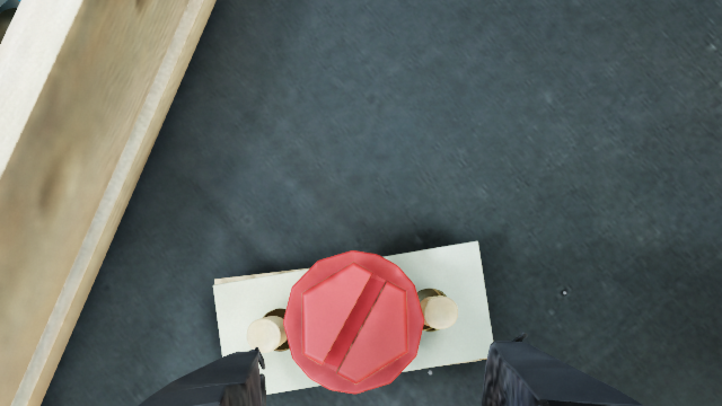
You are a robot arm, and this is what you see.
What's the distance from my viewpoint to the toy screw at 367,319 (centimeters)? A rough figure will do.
Approximately 18 cm.
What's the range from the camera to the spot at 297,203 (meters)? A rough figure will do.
Approximately 0.23 m.
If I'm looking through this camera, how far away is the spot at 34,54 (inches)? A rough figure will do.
Approximately 6 in.
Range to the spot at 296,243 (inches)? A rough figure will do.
Approximately 9 in.
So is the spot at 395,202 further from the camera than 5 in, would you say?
Yes.
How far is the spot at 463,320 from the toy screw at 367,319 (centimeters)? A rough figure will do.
Approximately 4 cm.
